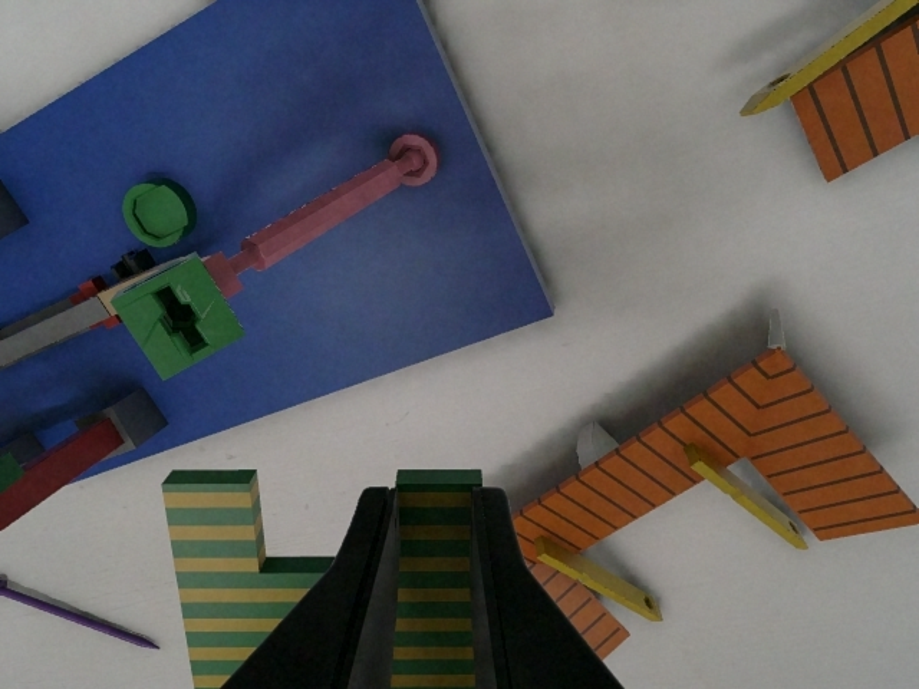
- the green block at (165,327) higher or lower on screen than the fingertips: Higher
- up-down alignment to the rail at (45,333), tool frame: 2 cm down
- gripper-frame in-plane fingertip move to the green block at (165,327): 7 cm left / 3 cm up
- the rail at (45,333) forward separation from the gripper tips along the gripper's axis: 21 cm
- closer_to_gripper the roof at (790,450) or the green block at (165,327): The green block
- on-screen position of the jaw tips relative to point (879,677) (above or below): Above
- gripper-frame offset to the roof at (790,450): 15 cm right / 6 cm down / 15 cm forward
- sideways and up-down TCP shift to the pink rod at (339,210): 4 cm left / 5 cm up
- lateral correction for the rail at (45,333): Left
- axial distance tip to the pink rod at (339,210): 14 cm
